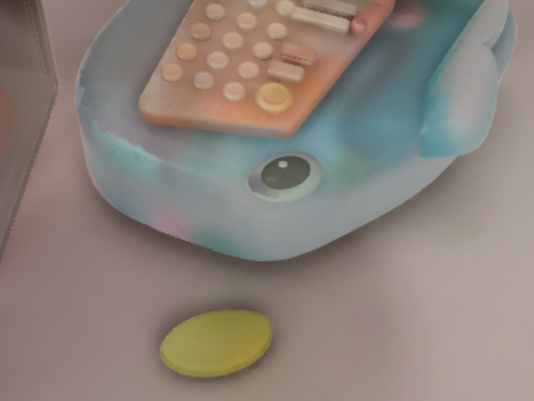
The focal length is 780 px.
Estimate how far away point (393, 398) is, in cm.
35.3
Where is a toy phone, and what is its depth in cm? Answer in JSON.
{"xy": [223, 83], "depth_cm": 33.9}
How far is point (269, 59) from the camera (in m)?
0.351
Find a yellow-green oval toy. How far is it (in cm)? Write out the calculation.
Position in the image: (210, 348)
Edges: (161, 343), (269, 343)
Apparent span = 269 - 161 = 108 px
True span: about 4.7 cm
Depth = focal length * true span / apparent span = 780 * 4.7 / 108 = 33.9 cm
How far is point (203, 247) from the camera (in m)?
0.380
